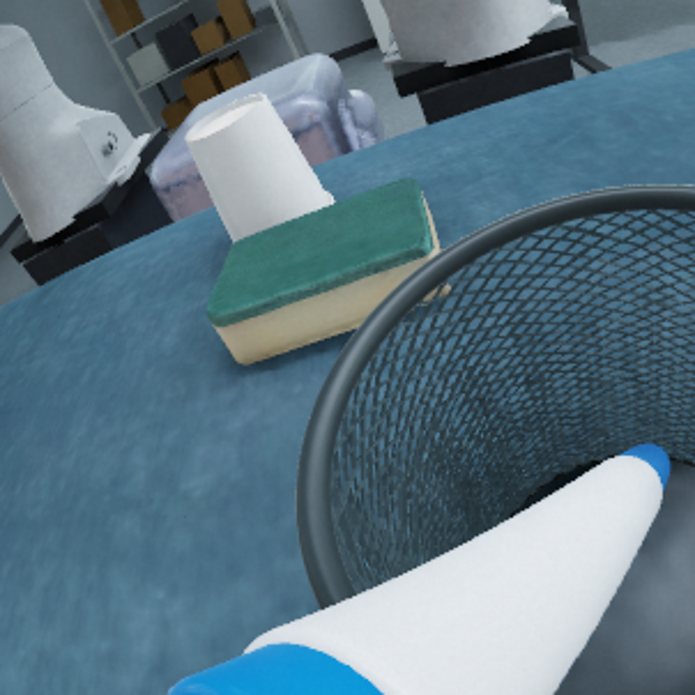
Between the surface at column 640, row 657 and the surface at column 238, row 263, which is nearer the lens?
surface at column 640, row 657
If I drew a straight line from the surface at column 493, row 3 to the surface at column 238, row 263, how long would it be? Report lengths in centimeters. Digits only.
30.9
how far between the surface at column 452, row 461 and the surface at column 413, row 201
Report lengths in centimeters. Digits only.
15.2
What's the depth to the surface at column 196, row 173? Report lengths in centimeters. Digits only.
48.3
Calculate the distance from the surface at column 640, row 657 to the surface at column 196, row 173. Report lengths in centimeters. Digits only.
50.0
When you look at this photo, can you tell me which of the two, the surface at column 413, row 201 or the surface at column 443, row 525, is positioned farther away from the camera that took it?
surface at column 413, row 201
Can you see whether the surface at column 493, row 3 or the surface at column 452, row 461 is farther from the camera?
surface at column 493, row 3
